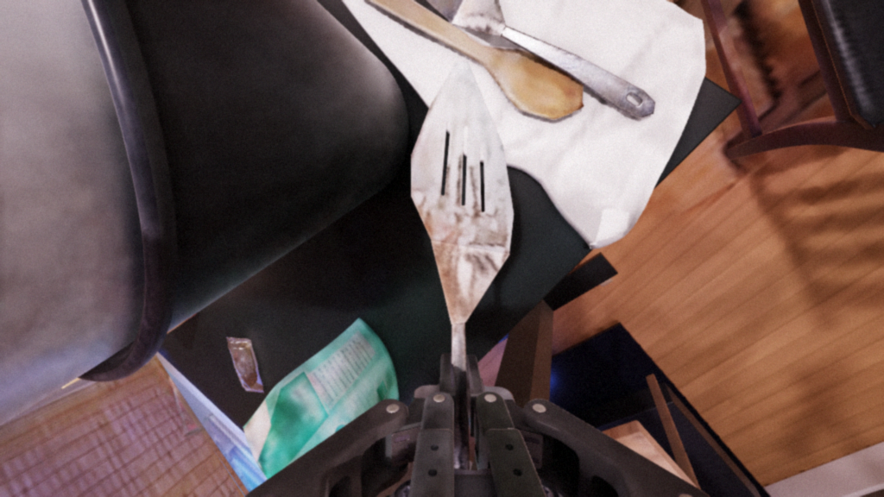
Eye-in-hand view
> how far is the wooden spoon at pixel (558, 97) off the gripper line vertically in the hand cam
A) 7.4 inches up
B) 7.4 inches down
A
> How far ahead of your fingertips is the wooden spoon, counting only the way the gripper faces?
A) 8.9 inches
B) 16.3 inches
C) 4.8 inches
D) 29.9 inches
C
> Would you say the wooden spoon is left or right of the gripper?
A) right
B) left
A
